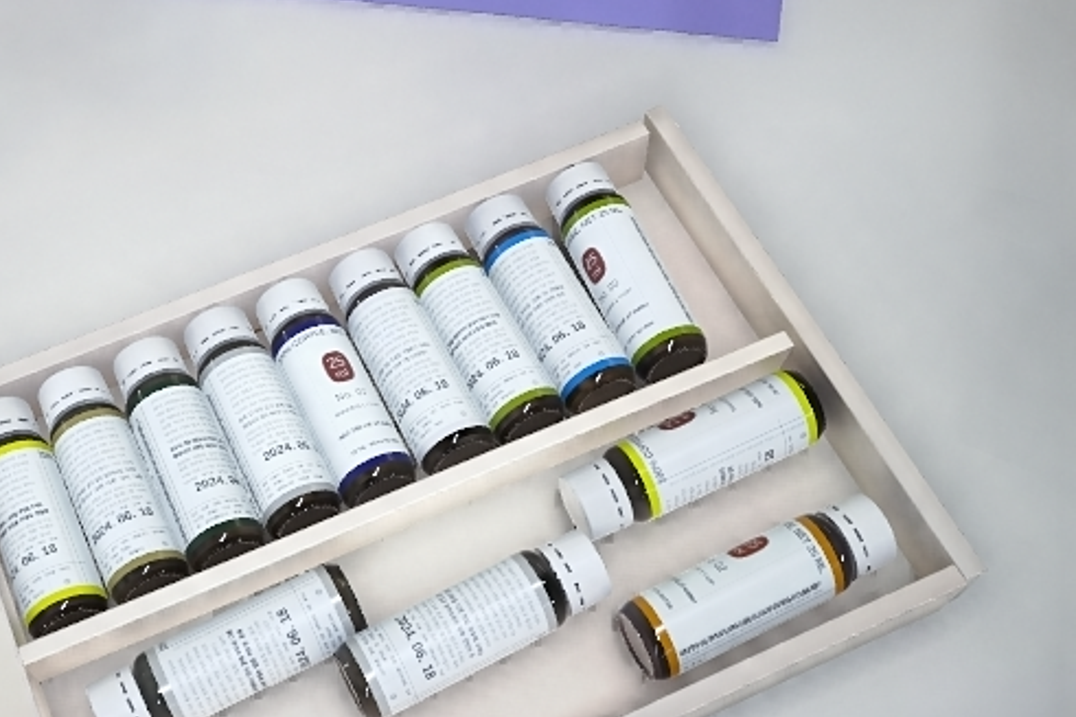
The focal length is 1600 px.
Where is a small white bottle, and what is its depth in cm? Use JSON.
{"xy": [684, 641], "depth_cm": 43.1}
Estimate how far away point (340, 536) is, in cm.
45.7
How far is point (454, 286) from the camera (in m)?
0.495
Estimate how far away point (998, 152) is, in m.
0.536
